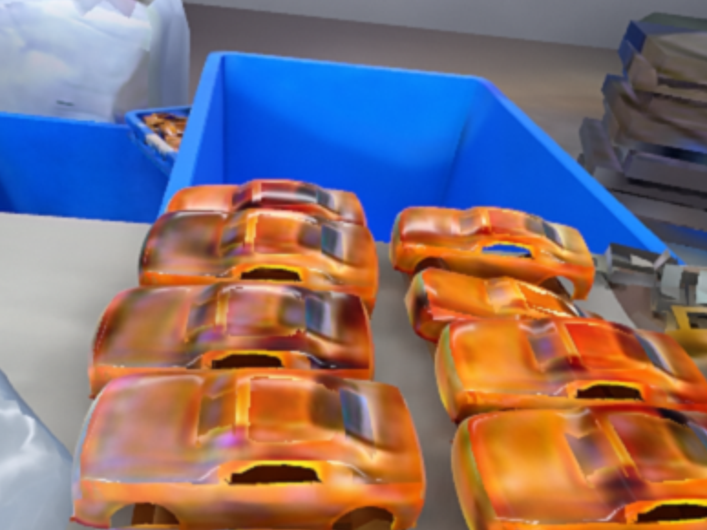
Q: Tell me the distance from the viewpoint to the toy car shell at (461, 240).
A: 35.7 cm
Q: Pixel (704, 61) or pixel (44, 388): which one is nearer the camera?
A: pixel (44, 388)
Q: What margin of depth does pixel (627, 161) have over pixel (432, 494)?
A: 110.9 cm
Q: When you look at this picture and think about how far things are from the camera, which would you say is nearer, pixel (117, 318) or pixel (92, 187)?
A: pixel (117, 318)
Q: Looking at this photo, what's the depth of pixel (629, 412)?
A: 24.1 cm
